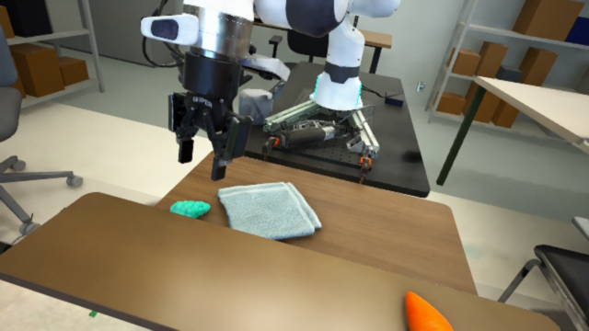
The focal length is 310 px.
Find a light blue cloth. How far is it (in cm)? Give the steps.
Position in the image: (290, 213)
Edge pixels: (227, 215), (310, 207)
Span in pixels = √((310 - 227)² + (215 - 207)²) = 83 px
True span ≈ 17.4 cm
Distance = focal length × true span / span in pixels = 310 × 17.4 / 83 = 65.0 cm
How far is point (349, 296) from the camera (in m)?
0.362
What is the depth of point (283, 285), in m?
0.364
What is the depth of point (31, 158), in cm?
187.9
